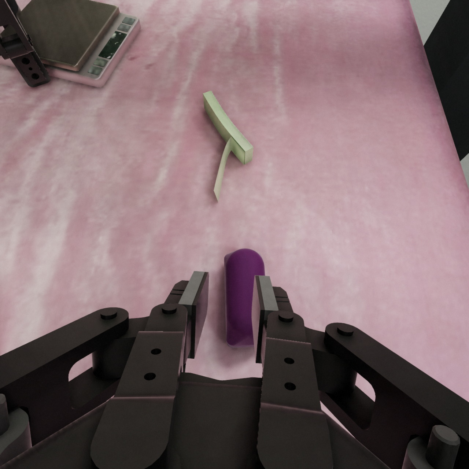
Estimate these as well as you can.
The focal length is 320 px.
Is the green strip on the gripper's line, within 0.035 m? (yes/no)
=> No.
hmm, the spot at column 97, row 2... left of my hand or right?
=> Easy: left.
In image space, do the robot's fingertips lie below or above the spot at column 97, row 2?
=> In the photo, the robot's fingertips are below the spot at column 97, row 2.
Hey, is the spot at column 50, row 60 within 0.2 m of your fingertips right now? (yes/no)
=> No.
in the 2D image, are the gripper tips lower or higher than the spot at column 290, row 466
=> The gripper tips are higher in the 2D image.
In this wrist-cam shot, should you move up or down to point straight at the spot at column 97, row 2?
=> Up, in its own frame.
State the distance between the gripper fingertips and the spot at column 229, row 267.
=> About 0.061 m straight-line.
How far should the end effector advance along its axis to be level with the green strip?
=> Roughly 0.163 m ahead of the tips.
